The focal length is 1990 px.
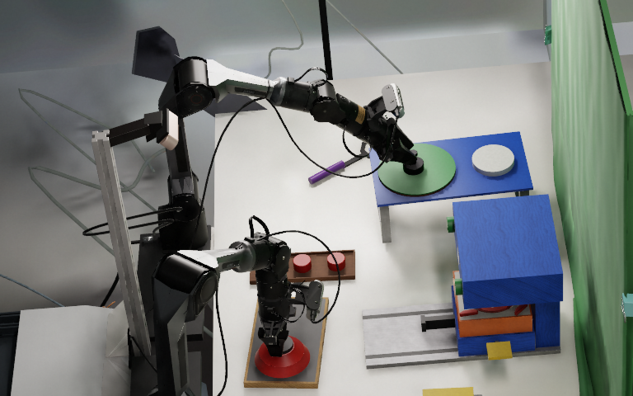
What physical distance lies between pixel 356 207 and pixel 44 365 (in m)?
0.73

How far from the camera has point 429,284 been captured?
392.3 cm

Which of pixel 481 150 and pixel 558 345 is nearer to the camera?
pixel 558 345

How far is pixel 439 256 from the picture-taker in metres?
3.98

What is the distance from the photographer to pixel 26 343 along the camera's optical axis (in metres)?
3.90

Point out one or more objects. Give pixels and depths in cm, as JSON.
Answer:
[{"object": "green cloth", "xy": [578, 338], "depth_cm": 377.4}, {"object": "machine", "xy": [508, 233], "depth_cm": 366.0}, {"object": "blue table", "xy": [474, 172], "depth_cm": 397.7}, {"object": "red bowl", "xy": [291, 365], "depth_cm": 373.2}]

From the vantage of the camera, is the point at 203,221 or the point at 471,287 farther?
the point at 203,221

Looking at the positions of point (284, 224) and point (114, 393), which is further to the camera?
point (284, 224)

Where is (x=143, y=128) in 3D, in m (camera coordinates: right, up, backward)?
(-0.303, 0.122, -3.499)

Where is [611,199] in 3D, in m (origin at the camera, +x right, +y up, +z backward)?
(0.480, -0.002, -3.250)

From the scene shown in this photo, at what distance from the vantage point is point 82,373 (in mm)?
3829

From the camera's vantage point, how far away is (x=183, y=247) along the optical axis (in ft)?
13.21

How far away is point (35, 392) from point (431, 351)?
2.489 feet

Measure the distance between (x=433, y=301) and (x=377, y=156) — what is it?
0.34 meters

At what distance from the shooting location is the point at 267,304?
3.65 m

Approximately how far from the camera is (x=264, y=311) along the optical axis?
3665 mm

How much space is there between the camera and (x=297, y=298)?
144.05 inches

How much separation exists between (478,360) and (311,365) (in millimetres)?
314
